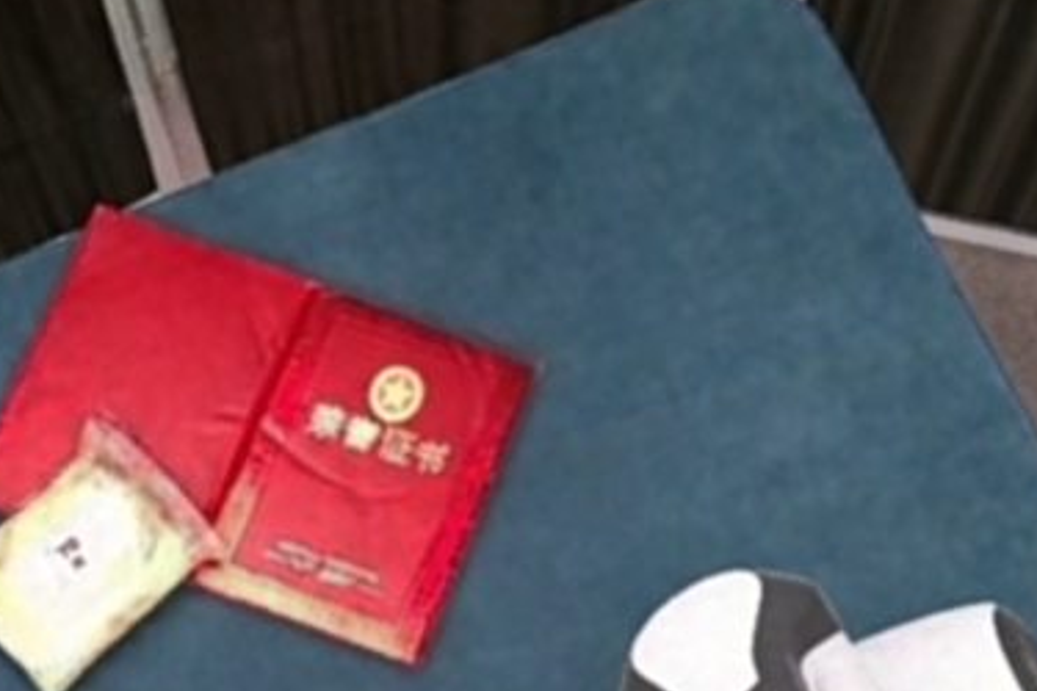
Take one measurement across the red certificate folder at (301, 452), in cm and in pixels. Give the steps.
Actual size: about 31.3 cm
Edge pixels: (30, 349), (475, 518)
Size in pixels = sqrt((475 - 30)^2 + (518 - 349)^2) = 476 px
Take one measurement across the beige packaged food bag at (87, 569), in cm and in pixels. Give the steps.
Actual size: about 10.1 cm
Edge pixels: (26, 509), (138, 620)
Size in pixels = sqrt((138 - 26)^2 + (620 - 509)^2) = 158 px
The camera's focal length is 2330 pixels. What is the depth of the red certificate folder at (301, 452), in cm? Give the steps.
Depth = focal length * actual size / size in pixels = 2330 * 31.3 / 476 = 153.2 cm
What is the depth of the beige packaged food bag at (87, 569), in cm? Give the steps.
Depth = focal length * actual size / size in pixels = 2330 * 10.1 / 158 = 148.9 cm
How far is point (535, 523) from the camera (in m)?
1.48
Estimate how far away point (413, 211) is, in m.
1.54
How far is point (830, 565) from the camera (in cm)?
146.3
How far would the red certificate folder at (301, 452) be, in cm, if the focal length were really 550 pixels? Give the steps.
Depth = focal length * actual size / size in pixels = 550 * 31.3 / 476 = 36.2 cm
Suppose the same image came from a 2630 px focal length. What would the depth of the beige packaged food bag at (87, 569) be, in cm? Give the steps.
Depth = focal length * actual size / size in pixels = 2630 * 10.1 / 158 = 168.1 cm
